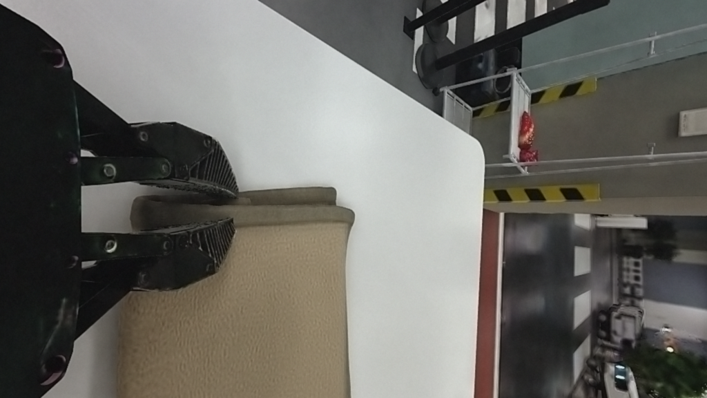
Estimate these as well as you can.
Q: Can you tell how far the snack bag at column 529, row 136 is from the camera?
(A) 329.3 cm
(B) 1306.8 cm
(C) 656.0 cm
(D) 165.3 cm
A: (D)
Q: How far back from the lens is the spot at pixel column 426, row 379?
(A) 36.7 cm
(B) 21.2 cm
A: (A)
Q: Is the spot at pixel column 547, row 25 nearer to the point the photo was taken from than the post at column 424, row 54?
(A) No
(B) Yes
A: (B)
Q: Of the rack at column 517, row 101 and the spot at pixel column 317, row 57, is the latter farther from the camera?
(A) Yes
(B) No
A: (B)
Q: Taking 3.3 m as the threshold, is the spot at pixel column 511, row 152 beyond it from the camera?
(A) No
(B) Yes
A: (A)
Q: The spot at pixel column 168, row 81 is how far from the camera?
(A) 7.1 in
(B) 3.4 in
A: (A)
